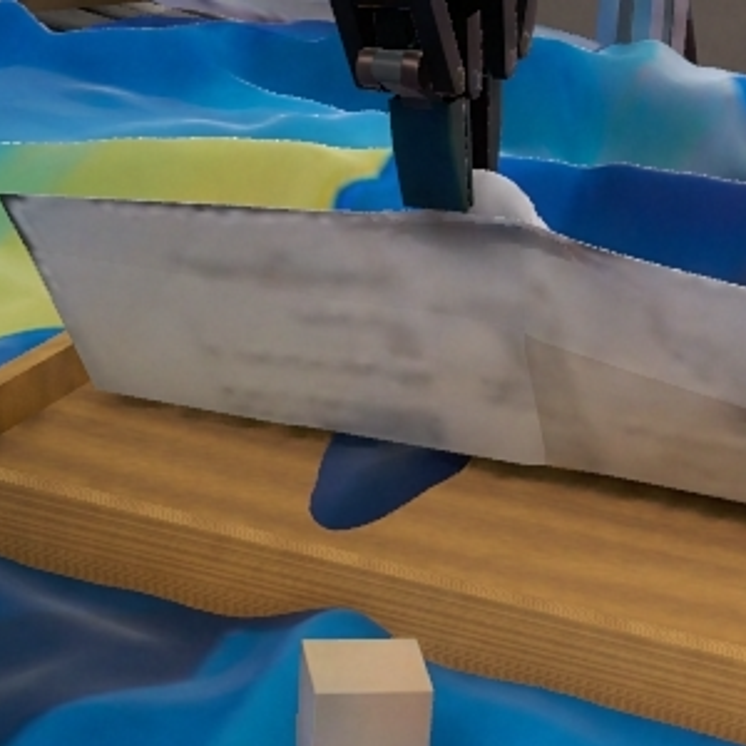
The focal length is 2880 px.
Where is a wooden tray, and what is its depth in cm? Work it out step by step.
Pixel: (565, 635)
Opposite edges: (407, 634), (423, 569)
Span in pixels = √((423 − 407)² + (634 − 569)²) = 67 px
Real span ≈ 1.9 cm
Distance = focal length × real span ÷ span in pixels = 2880 × 1.9 ÷ 67 = 81.7 cm
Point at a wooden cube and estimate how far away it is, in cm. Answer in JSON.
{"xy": [344, 702], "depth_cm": 72.0}
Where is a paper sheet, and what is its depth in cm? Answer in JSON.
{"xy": [598, 356], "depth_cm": 84.8}
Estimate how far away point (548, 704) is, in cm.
78.4
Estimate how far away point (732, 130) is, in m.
1.25
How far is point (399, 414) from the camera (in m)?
0.90
